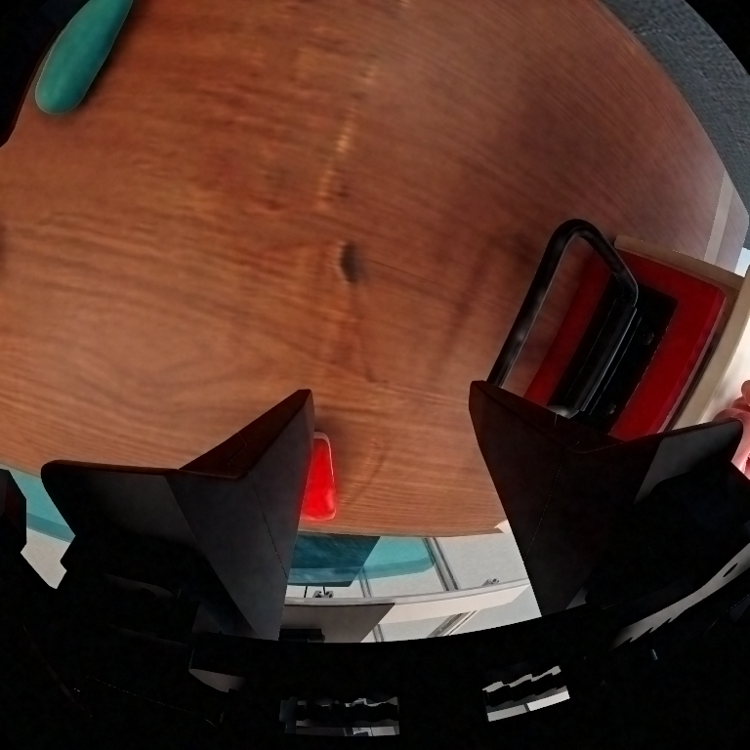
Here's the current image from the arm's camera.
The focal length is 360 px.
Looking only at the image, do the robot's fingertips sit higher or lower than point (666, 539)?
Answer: The robot's fingertips are higher in the image.
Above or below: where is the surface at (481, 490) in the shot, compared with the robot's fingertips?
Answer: The surface at (481, 490) appears below the robot's fingertips in the shot.
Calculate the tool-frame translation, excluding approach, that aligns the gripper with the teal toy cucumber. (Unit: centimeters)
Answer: Jog 12.3 centimeters to the left and 12.3 centimeters up.
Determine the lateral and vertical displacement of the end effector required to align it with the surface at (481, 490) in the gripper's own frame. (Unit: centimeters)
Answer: Translate 7.7 centimeters to the right and 12.7 centimeters down.
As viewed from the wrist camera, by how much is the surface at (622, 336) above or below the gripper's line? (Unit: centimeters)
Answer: 1.2 centimeters up relative to the gripper axis.
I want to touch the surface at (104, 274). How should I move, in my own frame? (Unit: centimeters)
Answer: That's 12.3 centimeters to the left, 4.4 centimeters up and 3.4 centimeters forward.
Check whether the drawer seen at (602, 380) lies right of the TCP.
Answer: yes
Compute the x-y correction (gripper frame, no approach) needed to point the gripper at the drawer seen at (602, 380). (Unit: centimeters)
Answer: In gripper coordinates, pointing the fingers straight at the drawer seen at (602, 380) calls for a shift of 10.8 centimeters to the right and 1.2 centimeters down.
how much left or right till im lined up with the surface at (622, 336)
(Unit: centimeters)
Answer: 11.4 centimeters to the right.
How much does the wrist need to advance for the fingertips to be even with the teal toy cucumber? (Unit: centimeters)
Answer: I'd say 2.2 centimeters.
